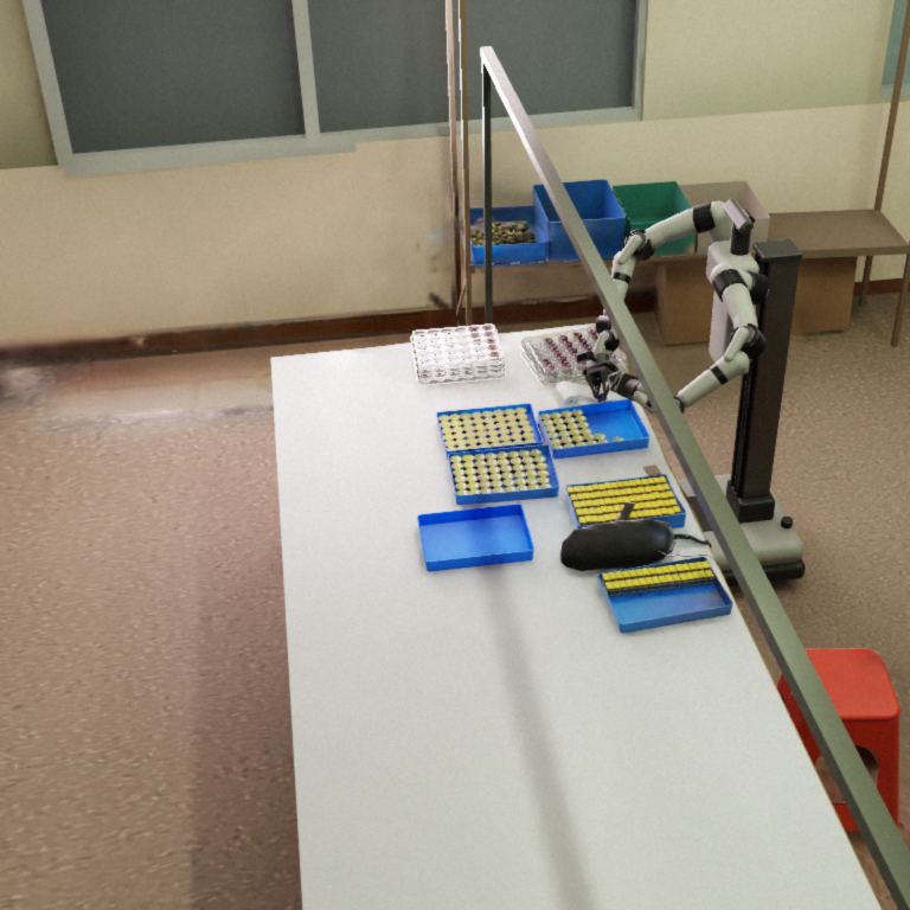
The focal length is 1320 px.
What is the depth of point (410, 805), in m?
3.02
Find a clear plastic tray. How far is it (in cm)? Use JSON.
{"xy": [542, 347], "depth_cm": 457.6}
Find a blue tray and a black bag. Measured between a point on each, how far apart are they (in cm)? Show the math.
Blue tray: at (710, 603), depth ~ 354.2 cm
Black bag: at (607, 542), depth ~ 363.9 cm
Difference in the image plane ~ 30.9 cm
Depth difference = 363.9 - 354.2 = 9.7 cm
Total distance = sqrt(difference in the image plane**2 + depth difference**2) = sqrt(30.9**2 + 9.7**2) = 32.4 cm
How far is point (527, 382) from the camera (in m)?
4.49
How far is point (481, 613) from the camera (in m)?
3.55
